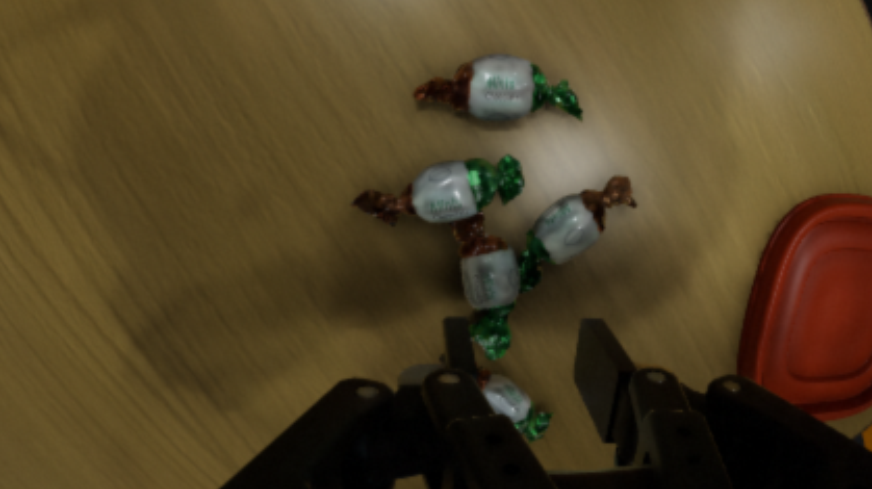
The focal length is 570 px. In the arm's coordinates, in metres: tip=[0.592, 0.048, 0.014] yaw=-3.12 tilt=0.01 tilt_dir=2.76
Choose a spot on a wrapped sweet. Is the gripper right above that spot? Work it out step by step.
Wrapped sweet: at (581, 217)
Spot straight below the gripper: (503, 301)
Offset right in the image ≈ 0.026 m
Offset up in the image ≈ 0.032 m
Image right, in the arm's axes = (cos(yaw), sin(yaw)) = (cos(-3.12), sin(-3.12)) = (-1.000, -0.022)
Image up, in the arm's axes = (-sin(yaw), cos(yaw)) = (0.022, -1.000)
Move = offset right × image right + offset up × image up = 0.026 × (-1.000, -0.022) + 0.032 × (0.022, -1.000) = (-0.025, -0.033) m
New position = tip + move = (0.592, 0.048) + (-0.025, -0.033) = (0.567, 0.015) m
Length of the move = √((-0.025)² + (-0.033)²) = 0.041 m
Lined up (within 0.02 m)? 0.041 ≥ 0.02, so no
